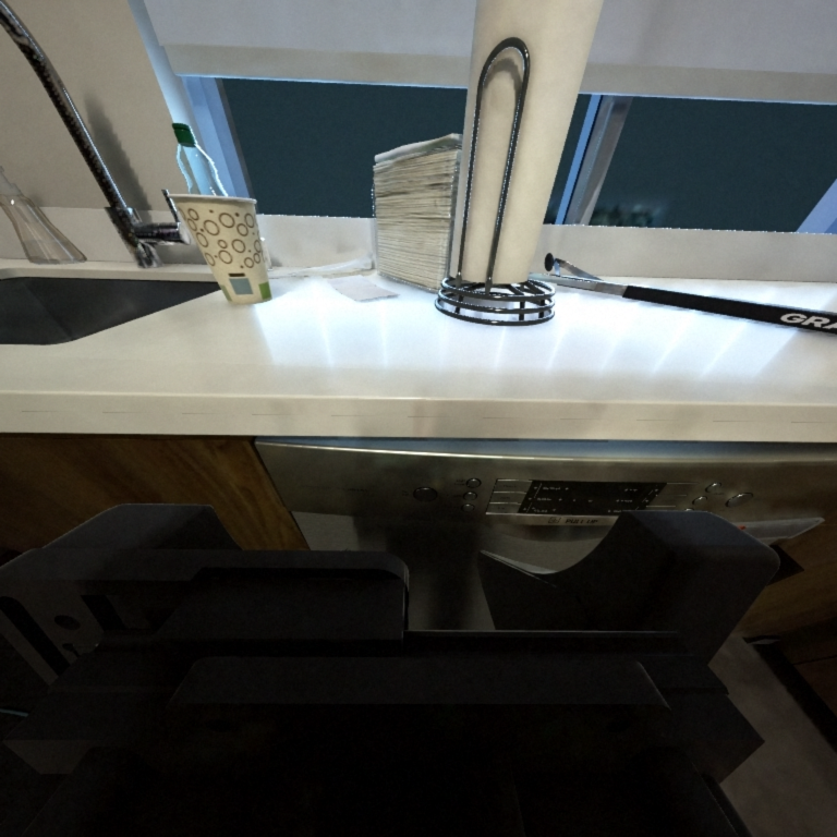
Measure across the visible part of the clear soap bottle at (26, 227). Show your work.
Actual size ≈ 7.3 cm
Edges: (17, 237), (43, 213)
Size in the image = sqrt((43 - 17)^2 + (237 - 213)^2) = 35 px
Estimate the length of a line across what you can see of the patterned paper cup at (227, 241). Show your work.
Actual size ≈ 7.8 cm
Edges: (203, 256), (258, 224)
Size in the image = sqrt((258 - 203)^2 + (256 - 224)^2) = 64 px
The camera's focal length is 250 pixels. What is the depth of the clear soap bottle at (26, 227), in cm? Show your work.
Depth = focal length * actual size / size in the image = 250 * 7.3 / 35 = 52.1 cm
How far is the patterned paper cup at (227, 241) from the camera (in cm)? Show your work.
Depth = focal length * actual size / size in the image = 250 * 7.8 / 64 = 30.5 cm
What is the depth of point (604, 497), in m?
0.227
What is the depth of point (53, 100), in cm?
41.5
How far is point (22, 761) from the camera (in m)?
0.550
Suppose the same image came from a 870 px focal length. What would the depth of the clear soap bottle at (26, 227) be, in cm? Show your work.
Depth = focal length * actual size / size in the image = 870 * 7.3 / 35 = 181.5 cm
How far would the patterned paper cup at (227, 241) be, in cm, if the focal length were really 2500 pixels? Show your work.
Depth = focal length * actual size / size in the image = 2500 * 7.8 / 64 = 304.7 cm
